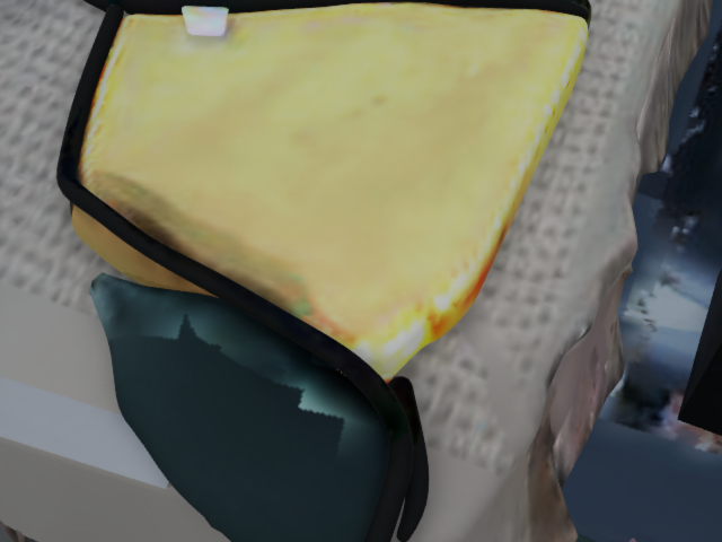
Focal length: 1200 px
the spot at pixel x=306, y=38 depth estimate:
50.9 cm
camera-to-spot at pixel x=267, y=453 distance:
40.1 cm
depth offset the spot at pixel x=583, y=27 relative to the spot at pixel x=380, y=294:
8.1 cm
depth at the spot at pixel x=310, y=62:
49.9 cm
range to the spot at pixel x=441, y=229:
45.0 cm
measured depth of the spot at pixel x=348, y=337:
42.0 cm
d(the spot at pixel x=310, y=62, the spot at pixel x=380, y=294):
12.0 cm
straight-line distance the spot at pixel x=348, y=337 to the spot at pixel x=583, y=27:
18.6 cm
